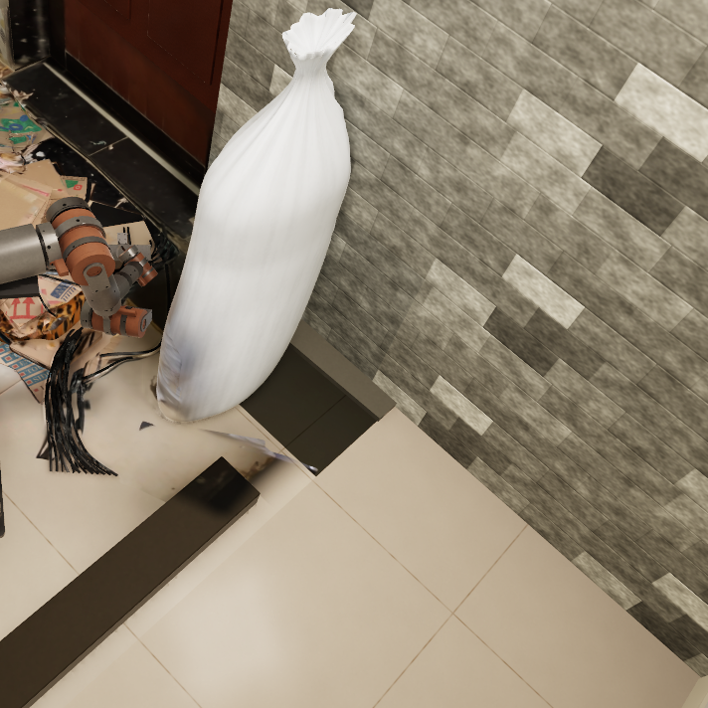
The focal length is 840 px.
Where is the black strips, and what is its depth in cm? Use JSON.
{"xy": [59, 437], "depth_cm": 210.7}
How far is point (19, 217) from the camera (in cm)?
238.7
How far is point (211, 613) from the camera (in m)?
1.968
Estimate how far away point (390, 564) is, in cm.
212.2
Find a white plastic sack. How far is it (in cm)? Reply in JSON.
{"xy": [271, 194], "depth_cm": 180.5}
